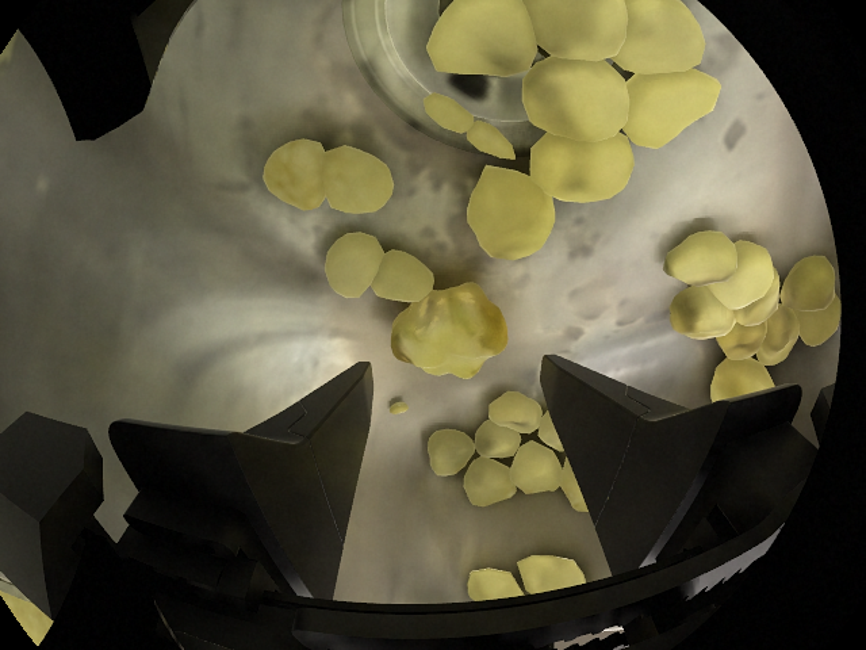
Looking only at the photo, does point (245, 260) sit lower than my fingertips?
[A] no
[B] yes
[A] no

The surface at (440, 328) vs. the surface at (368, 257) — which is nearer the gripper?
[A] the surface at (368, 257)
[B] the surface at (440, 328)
[B] the surface at (440, 328)

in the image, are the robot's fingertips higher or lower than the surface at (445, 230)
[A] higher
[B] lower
[B] lower

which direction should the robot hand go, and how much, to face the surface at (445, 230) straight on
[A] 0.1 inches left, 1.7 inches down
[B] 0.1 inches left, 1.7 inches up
[B] 0.1 inches left, 1.7 inches up

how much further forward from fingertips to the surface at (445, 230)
0.7 inches

